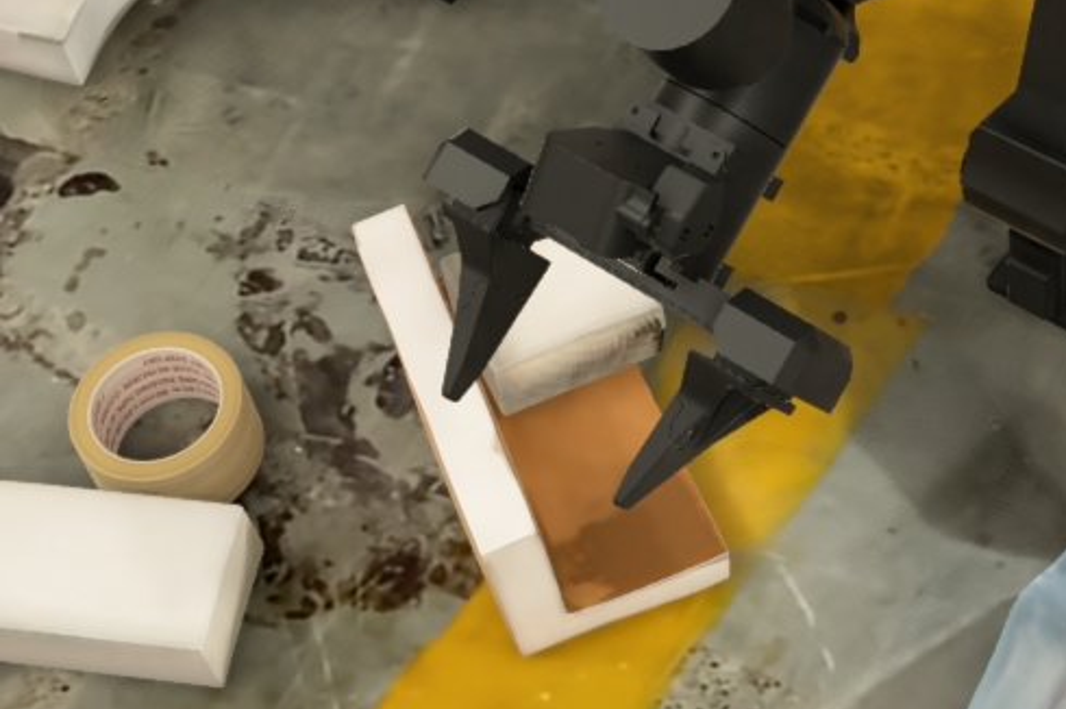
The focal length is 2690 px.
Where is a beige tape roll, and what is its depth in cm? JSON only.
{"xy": [157, 359], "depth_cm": 150.4}
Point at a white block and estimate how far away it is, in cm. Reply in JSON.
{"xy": [85, 573], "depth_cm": 142.2}
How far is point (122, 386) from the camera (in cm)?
150.6
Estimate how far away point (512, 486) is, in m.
1.343
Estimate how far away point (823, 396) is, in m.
1.052
